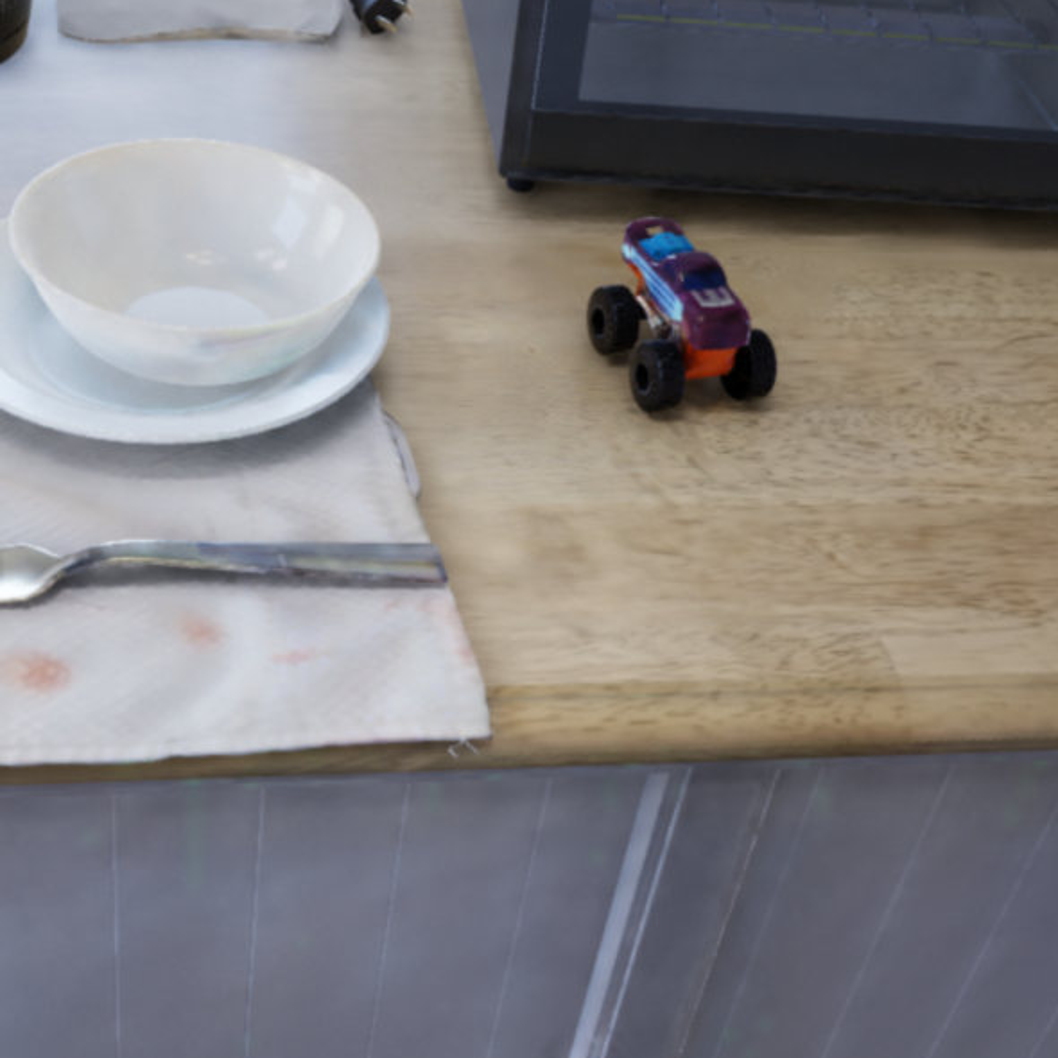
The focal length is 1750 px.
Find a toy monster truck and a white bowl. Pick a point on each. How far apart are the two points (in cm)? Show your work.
Toy monster truck: at (694, 278), depth ~ 66.5 cm
White bowl: at (266, 286), depth ~ 69.7 cm
Offset in the image plane ~ 16.5 cm
Depth offset = 69.7 - 66.5 = 3.2 cm
Total distance = sqrt(offset in the image plane**2 + depth offset**2) = sqrt(16.5**2 + 3.2**2) = 16.8 cm
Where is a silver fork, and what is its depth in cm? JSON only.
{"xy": [31, 574], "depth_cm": 56.3}
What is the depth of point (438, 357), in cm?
69.4
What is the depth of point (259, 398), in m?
0.630
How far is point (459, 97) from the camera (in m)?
0.870
